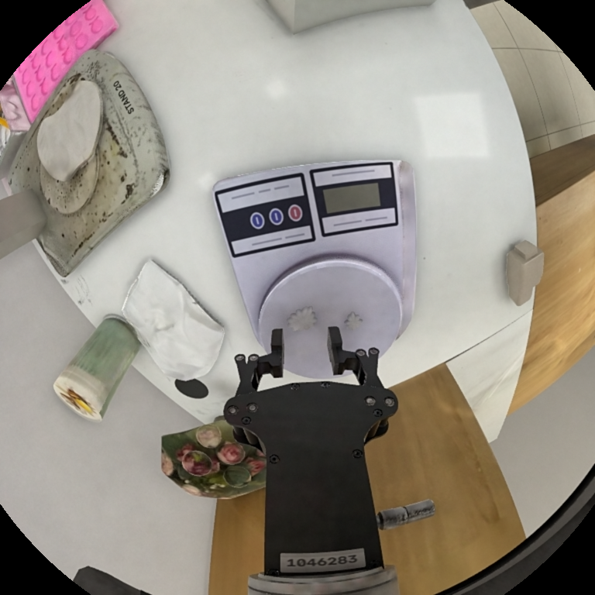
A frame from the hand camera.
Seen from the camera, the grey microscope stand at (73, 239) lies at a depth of 18.6 cm.
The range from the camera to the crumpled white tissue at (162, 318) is 24.4 cm.
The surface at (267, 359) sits 15.5 cm from the camera.
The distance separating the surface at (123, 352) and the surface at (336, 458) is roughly 26.6 cm.
